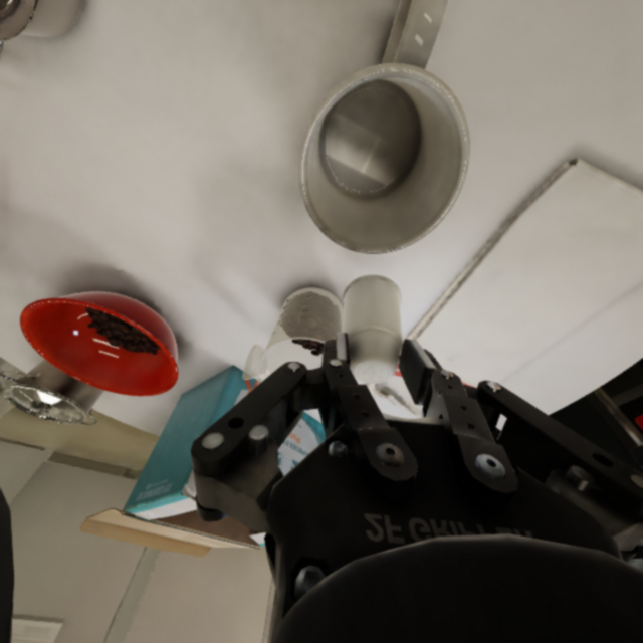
What's the z-distance of the white mug at (373, 144) from the camera? Answer: ~0.200 meters.
Now determine: the white container at (369, 304) or the red bowl at (106, 371), which is farther from the camera? Answer: The red bowl.
Need to know if the steel pot lid at (60, 406) is further from the camera than the point at (608, 31). Answer: Yes.
distance camera the point at (618, 401) Answer: ~1.340 meters.
Based on this photo, what's the distance between the red bowl at (106, 371) and the steel pot lid at (60, 406)? Answer: ~0.083 meters.
Could you estimate how far the point at (219, 446) is from the camera? Answer: ~0.076 meters.
From the camera's viewpoint, is the point at (368, 226) closer in than the point at (560, 528)? Answer: No.
From the white mug at (373, 144), how far is the white container at (369, 304)? Answer: ~0.122 meters.
